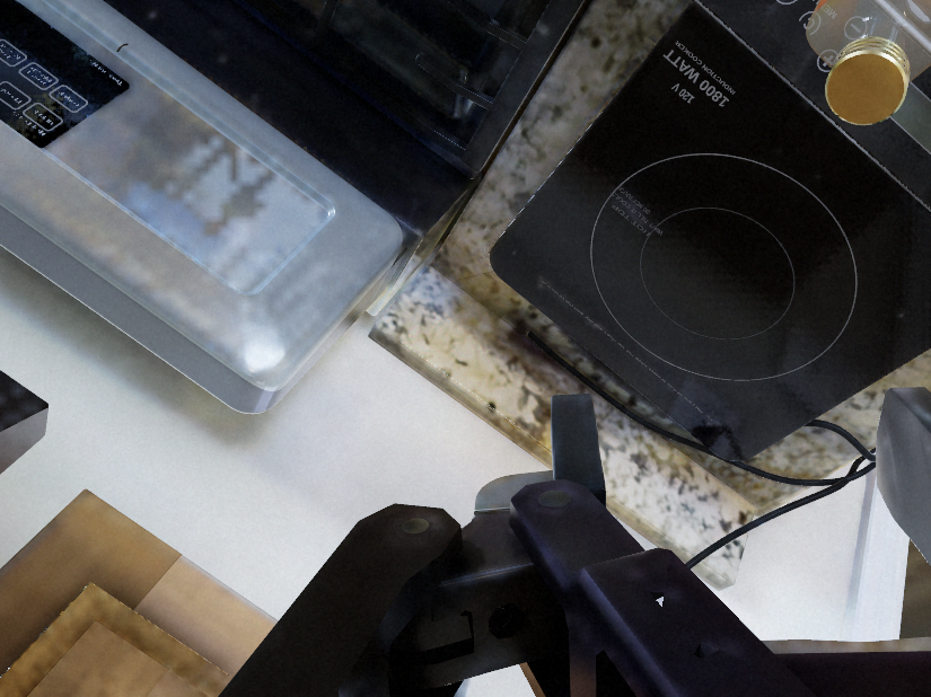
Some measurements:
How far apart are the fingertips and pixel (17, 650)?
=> About 9.7 inches
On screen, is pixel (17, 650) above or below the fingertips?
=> Below
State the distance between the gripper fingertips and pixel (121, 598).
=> About 9.3 inches
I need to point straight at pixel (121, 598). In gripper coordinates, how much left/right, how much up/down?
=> Left 7.2 inches, down 4.3 inches
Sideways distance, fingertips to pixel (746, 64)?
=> Right 3.5 inches
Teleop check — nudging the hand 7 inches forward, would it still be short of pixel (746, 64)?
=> Yes
